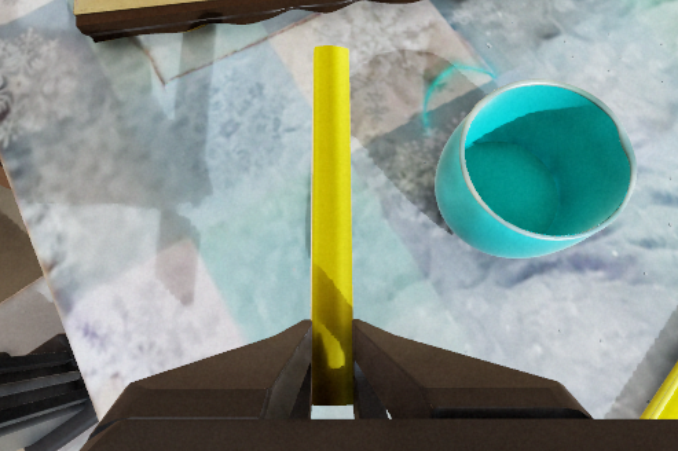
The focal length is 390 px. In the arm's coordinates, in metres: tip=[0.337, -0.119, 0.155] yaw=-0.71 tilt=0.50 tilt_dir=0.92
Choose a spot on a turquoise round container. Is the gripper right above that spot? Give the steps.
Turquoise round container: at (581, 168)
Going straight down, the gripper lands at: (332, 332)
Error right in the image ~ 0.125 m
Error up in the image ~ 0.081 m
Image right, in the arm's axes = (cos(yaw), sin(yaw)) = (cos(-0.71), sin(-0.71)) = (0.758, -0.652)
Image up, in the arm's axes = (-sin(yaw), cos(yaw)) = (0.652, 0.758)
Move = error right * image right + error up * image up = 0.125 * (0.758, -0.652) + 0.081 * (0.652, 0.758) = (0.148, -0.020) m
Target = tip + move = (0.337, -0.119) + (0.148, -0.020) = (0.485, -0.139) m
Length of the move = sqrt(0.148**2 + (-0.020)**2) = 0.149 m
Lined up (within 0.02 m)? 0.149 >= 0.02, so no
